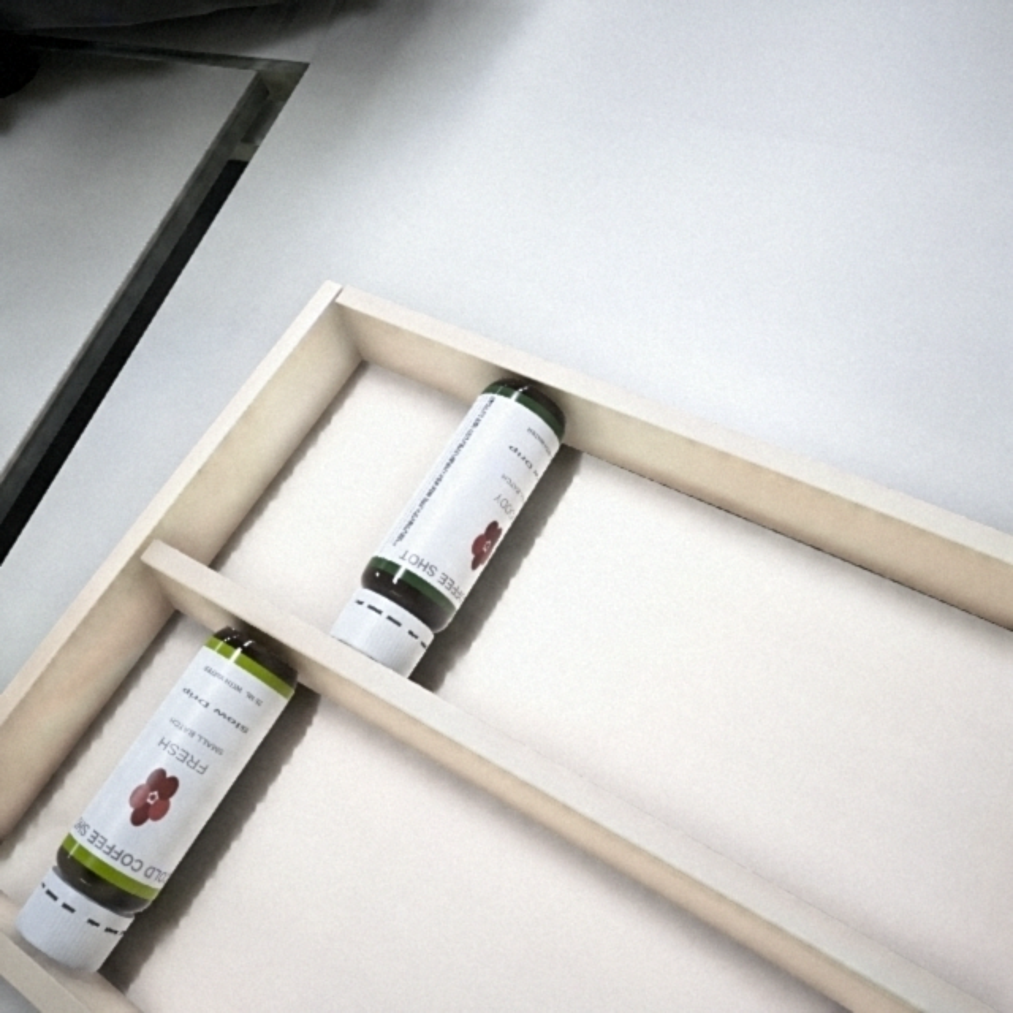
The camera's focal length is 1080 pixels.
**How much jaw opening does the green banded bottle seen at (179,803) require?**
Approximately 2.3 centimetres.

